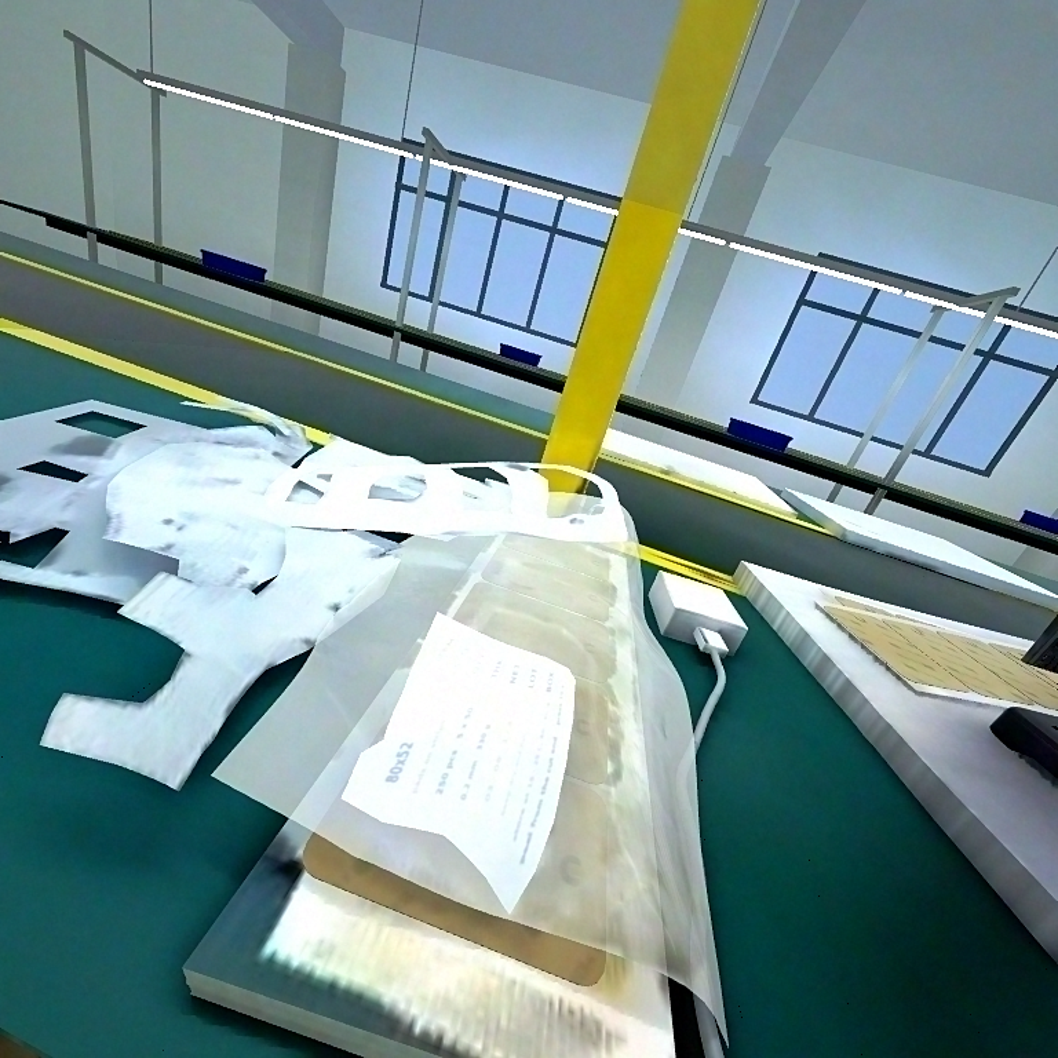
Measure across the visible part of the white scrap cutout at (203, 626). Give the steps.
Physical size ≈ 4.9 cm
Endpoints: (153, 578), (257, 677)
Size in pixels = sqrt((257 - 153)^2 + (677 - 578)^2) = 144 px
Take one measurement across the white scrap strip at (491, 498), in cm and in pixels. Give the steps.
Physical size ≈ 21.5 cm
Endpoints: (267, 488), (619, 505)
Size in pixels = sqrt((619 - 267)^2 + (505 - 488)^2) = 352 px
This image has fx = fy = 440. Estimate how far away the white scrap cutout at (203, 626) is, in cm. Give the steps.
Depth = focal length * physical size / size in pixels = 440 * 4.9 / 144 = 15.0 cm
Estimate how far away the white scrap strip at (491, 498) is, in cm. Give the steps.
Depth = focal length * physical size / size in pixels = 440 * 21.5 / 352 = 26.9 cm
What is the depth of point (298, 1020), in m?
0.09
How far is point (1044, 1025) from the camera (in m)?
0.14
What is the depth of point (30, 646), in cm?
15.2
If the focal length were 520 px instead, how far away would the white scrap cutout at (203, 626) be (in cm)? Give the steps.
Depth = focal length * physical size / size in pixels = 520 * 4.9 / 144 = 17.7 cm
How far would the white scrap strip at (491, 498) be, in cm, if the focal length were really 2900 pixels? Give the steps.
Depth = focal length * physical size / size in pixels = 2900 * 21.5 / 352 = 177.1 cm
